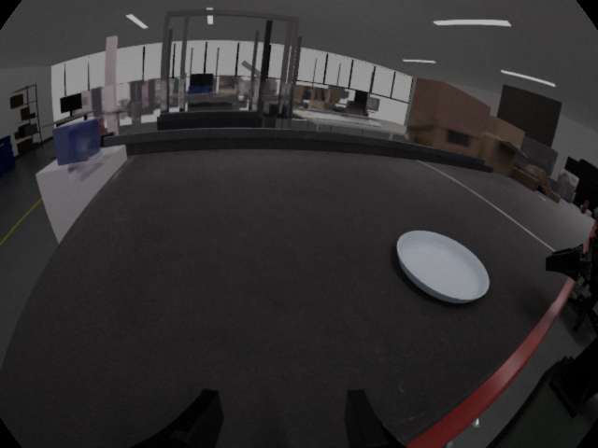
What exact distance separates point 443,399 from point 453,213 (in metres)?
0.571

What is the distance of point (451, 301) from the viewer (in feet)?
1.011

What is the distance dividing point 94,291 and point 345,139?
3.207 feet

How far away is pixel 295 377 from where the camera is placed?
216mm

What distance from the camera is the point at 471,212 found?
0.656 meters

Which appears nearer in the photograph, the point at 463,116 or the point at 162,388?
the point at 162,388

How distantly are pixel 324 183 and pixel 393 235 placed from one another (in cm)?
26.8

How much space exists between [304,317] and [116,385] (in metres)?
0.234

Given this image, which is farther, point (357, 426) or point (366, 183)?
point (366, 183)

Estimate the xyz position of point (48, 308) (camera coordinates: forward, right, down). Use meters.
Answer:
(0.199, -0.352, 0.119)

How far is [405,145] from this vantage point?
1069 mm

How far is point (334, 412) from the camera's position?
0.185 meters

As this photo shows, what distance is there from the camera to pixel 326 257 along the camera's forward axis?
1.290 feet

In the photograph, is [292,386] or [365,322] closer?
[292,386]

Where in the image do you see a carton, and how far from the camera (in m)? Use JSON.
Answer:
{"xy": [463, 107], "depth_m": 1.073}

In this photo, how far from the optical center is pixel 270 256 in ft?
1.244

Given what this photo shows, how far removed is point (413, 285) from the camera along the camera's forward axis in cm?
35.3

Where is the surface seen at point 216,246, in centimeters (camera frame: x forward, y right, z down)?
(38.1, -13.4, 3.7)
